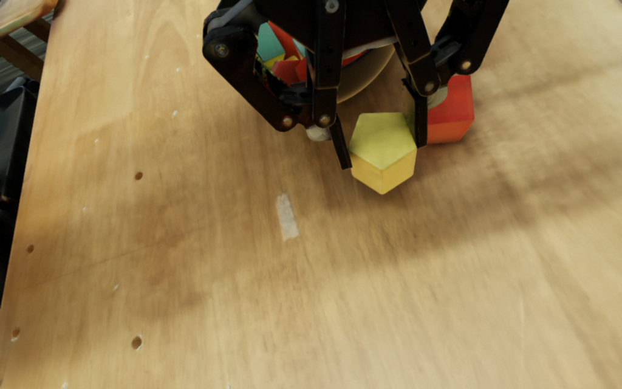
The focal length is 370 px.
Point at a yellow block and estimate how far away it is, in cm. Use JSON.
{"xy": [382, 149], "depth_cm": 21.9}
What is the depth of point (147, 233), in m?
0.342
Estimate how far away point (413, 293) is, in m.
0.255
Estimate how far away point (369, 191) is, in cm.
29.5
